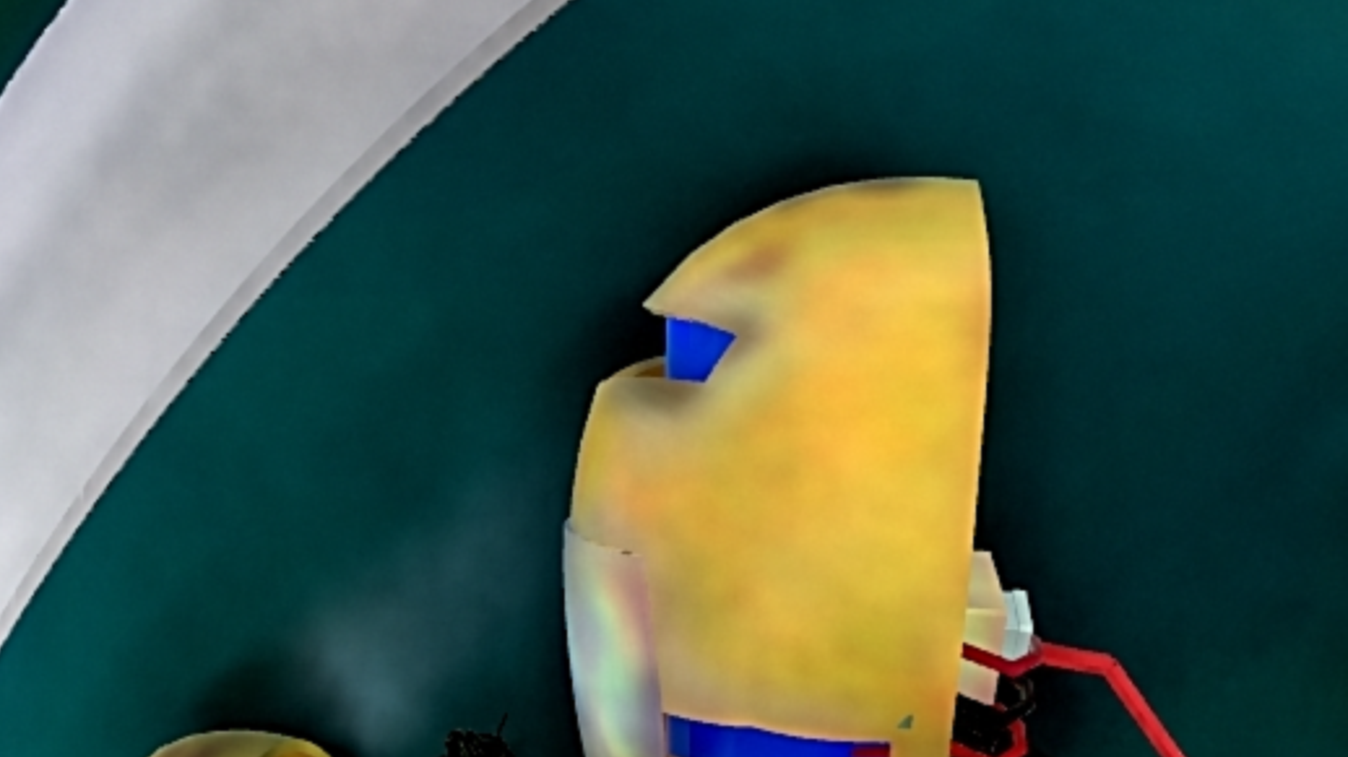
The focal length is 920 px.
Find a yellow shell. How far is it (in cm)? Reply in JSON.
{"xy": [836, 667], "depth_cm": 7.4}
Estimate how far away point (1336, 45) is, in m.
0.086
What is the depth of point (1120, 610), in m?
0.105
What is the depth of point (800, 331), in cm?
6.8
